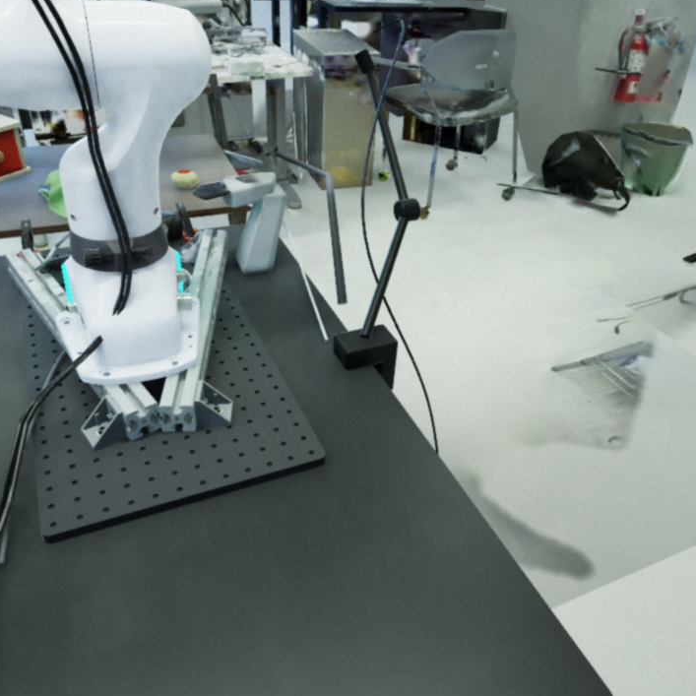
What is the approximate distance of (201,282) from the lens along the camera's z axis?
1006 mm

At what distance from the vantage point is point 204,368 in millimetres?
873

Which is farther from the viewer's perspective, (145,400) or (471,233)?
(471,233)

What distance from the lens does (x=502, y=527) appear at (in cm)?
160.7

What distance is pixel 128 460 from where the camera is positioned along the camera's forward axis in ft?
2.487

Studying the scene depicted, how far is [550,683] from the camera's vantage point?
0.584 m

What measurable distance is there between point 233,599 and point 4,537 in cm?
23.9

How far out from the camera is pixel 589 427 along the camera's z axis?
6.248ft

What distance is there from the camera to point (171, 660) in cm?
58.7

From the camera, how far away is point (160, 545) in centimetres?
68.2

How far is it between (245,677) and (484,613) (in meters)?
0.227

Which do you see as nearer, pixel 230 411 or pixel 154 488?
pixel 154 488

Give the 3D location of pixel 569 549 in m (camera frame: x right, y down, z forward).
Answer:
(0.517, 0.470, 1.559)

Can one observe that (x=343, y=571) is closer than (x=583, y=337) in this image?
Yes

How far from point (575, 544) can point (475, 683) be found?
3.577 feet

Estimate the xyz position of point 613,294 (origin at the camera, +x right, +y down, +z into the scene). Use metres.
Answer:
(1.005, -0.201, 2.514)

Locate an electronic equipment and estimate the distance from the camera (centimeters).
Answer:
(258, 254), 111.7 centimeters

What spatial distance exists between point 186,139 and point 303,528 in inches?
49.04
